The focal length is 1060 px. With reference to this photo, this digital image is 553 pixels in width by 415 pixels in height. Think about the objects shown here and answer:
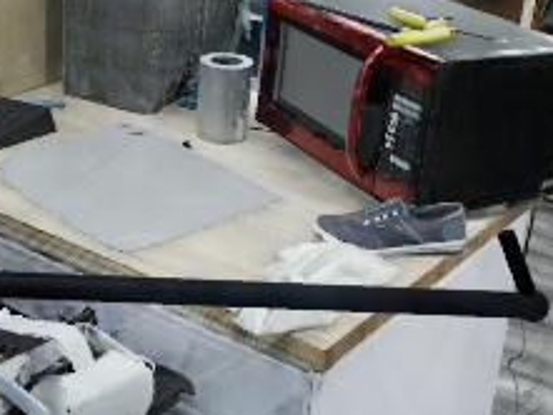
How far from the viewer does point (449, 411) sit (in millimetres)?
1999

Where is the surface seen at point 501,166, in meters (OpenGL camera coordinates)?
(0.372, 0.069, -1.791)

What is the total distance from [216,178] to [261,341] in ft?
1.617

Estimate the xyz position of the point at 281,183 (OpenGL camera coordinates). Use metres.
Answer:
(0.008, 0.042, -1.883)

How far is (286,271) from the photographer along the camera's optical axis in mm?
1505

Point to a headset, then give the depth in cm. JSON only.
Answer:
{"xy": [61, 403], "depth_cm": 129.1}

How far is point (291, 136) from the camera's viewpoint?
1969mm

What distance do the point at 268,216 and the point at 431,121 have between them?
307 mm

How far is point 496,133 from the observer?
1.753 metres

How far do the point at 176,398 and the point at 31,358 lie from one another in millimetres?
207

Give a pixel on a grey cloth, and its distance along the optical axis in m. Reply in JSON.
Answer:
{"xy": [166, 186], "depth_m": 1.822}

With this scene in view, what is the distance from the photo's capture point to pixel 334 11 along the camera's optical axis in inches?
72.22

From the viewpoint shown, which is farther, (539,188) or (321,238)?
(539,188)

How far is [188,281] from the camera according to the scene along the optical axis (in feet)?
3.500

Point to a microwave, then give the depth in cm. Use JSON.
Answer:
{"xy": [326, 81], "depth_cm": 186.8}

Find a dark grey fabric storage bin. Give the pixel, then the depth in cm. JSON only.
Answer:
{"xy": [188, 6], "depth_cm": 211.9}

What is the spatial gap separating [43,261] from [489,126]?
745 millimetres

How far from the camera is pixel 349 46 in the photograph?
5.904 ft

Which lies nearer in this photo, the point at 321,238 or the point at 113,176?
the point at 321,238

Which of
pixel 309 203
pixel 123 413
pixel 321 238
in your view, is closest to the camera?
pixel 123 413

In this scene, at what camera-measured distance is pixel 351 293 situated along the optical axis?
107.6 centimetres
